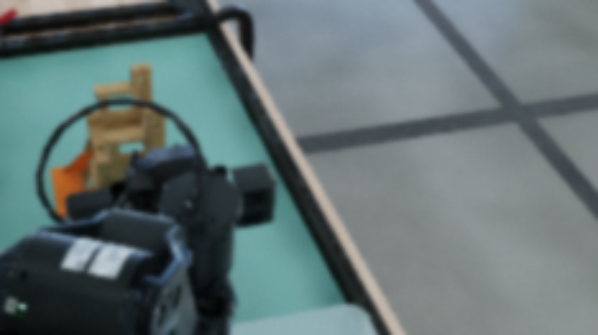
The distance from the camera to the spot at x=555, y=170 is 2.43 m.
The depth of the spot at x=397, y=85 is 2.68 m.
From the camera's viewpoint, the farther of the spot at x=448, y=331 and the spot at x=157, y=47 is the spot at x=448, y=331.
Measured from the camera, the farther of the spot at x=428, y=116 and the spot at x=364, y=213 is the spot at x=428, y=116.
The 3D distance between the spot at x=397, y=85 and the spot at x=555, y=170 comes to 0.55 m.
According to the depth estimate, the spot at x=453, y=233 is 2.20 m from the camera.
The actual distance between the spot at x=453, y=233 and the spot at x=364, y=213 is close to 0.23 m.
